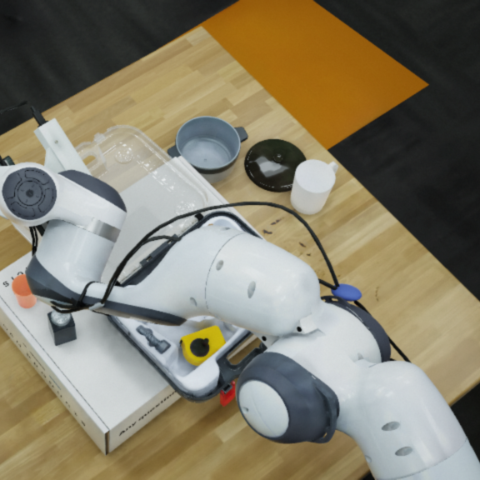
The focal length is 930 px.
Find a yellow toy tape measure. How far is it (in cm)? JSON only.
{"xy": [199, 347], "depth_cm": 142.9}
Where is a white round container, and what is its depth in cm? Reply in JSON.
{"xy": [311, 187], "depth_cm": 167.7}
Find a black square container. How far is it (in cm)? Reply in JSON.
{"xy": [60, 338], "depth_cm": 144.2}
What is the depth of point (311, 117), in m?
2.792
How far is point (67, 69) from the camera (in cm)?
284.3
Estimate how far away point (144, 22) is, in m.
2.956
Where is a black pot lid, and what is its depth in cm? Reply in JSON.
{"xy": [273, 167], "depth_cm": 177.7}
